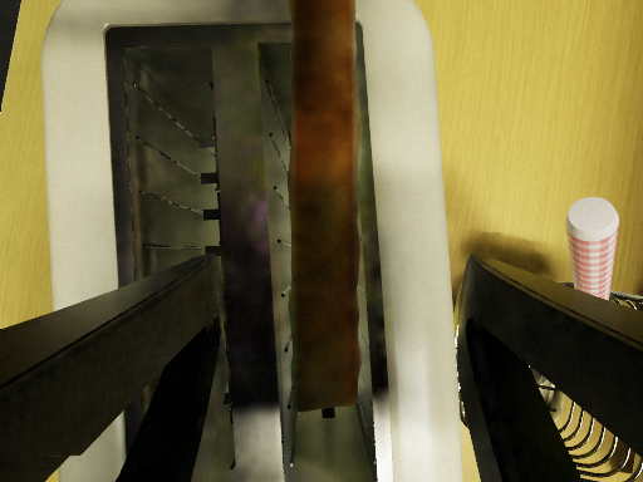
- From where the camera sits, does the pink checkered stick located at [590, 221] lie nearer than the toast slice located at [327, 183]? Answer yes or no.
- No
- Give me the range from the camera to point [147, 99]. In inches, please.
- Roughly 6.2 in
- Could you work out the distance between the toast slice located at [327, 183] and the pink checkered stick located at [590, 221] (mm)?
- Roughly 83 mm
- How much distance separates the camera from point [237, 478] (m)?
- Roughly 0.136 m
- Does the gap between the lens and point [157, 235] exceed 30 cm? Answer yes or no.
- No
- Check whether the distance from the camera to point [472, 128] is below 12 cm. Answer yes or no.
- No
